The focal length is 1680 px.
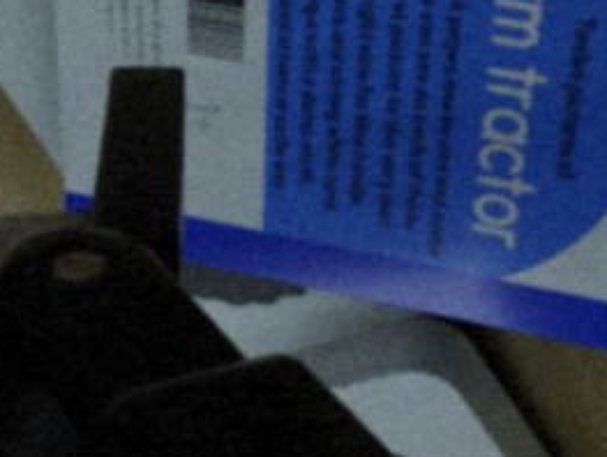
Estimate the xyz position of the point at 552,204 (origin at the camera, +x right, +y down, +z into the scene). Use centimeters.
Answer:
(3.7, -0.4, 25.3)

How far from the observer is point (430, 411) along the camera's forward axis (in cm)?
28.5

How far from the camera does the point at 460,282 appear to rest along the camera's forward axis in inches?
10.47

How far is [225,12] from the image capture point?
0.252m

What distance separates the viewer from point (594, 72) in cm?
23.9

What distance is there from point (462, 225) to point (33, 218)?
0.131 metres

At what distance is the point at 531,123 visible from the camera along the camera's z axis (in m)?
0.247

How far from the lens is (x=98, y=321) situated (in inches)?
4.46

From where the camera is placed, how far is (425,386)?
281mm

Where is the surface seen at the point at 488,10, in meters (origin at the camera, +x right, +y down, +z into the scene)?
(0.026, -0.031, 0.239)

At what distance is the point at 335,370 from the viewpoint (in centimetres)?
29.0

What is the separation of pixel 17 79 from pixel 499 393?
99mm

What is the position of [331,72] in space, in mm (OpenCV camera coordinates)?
(4, -23, 252)

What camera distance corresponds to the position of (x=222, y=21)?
0.253 metres
